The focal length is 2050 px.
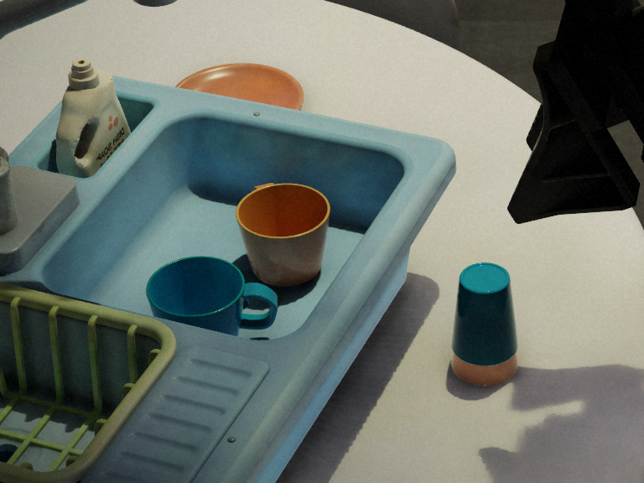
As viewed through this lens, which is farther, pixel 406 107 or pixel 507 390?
pixel 406 107

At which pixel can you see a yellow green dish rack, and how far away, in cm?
(158, 366), 111.4 cm

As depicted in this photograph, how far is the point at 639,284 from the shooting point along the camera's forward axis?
1.324 metres

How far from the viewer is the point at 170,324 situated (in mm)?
1155

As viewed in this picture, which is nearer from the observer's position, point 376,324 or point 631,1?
point 631,1

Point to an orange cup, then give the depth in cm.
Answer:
[296,223], 130.1 cm

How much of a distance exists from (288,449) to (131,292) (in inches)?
6.38

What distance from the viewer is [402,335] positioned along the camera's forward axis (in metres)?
1.293

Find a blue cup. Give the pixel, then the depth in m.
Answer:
(224, 293), 1.238 m

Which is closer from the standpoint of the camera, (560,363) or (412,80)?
(560,363)

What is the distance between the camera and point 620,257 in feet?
4.421

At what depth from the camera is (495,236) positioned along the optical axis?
1373mm

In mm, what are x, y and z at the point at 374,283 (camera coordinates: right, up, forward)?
(30, -24, 1184)

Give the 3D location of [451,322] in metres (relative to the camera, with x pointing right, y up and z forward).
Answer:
(0.082, -0.051, 1.302)

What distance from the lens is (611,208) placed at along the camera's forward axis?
1111 mm

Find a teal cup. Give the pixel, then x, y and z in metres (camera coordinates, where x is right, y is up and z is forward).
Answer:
(488, 314), at (0.099, -0.044, 1.223)

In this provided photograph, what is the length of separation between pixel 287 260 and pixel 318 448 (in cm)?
12.0

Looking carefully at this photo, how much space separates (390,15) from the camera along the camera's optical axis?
7.124ft

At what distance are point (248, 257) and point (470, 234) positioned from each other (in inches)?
6.92

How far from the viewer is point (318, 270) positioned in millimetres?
1282

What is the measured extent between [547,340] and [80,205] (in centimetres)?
30.1
